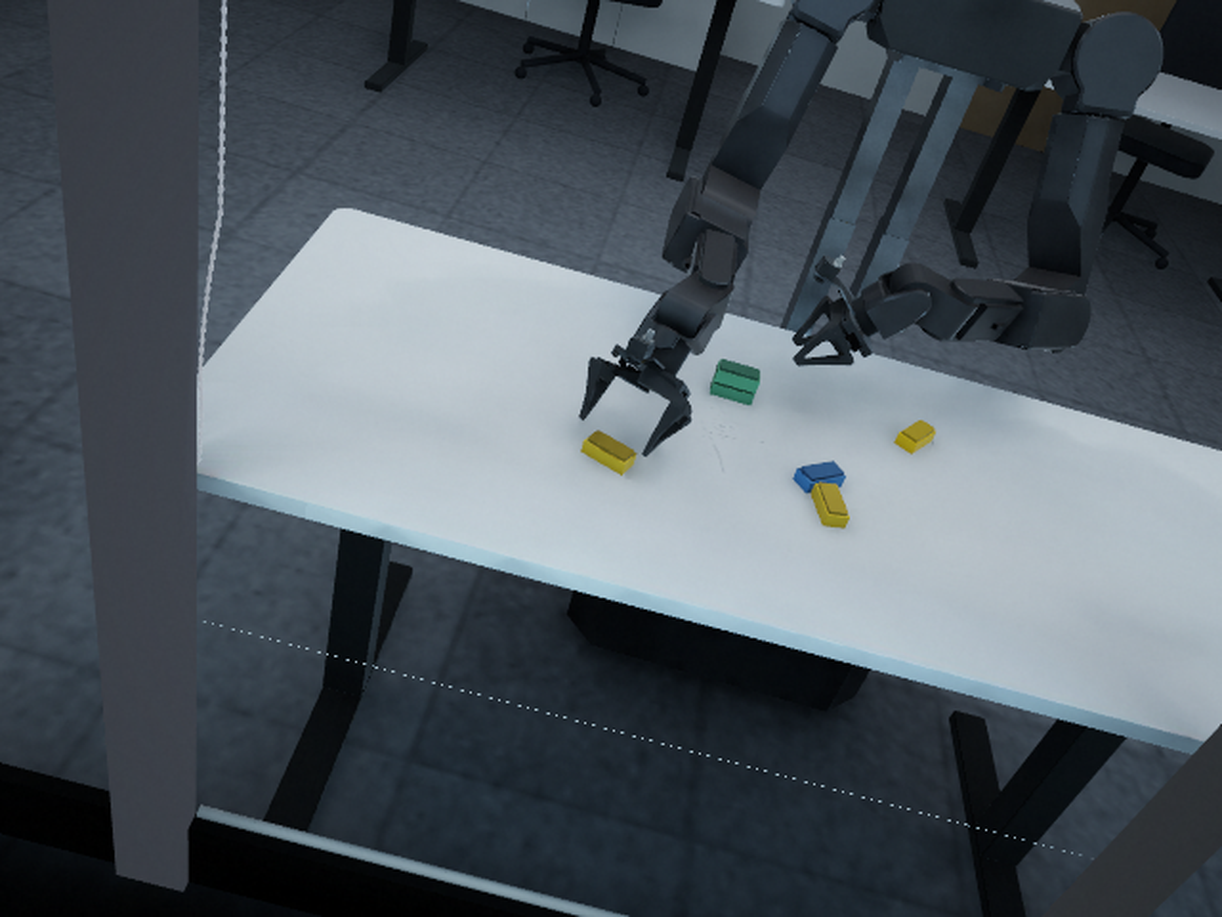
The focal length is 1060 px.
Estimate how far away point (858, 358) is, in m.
1.744
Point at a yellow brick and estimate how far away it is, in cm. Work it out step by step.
Location: (621, 459)
Edge pixels: (586, 438), (632, 466)
Size in the image = sqrt((632 - 586)^2 + (466 - 438)^2) = 54 px
Actual size: about 6.9 cm
Depth = focal length * actual size / size in the image = 1060 * 6.9 / 54 = 135.4 cm
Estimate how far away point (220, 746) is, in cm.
174.7
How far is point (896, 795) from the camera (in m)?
2.004
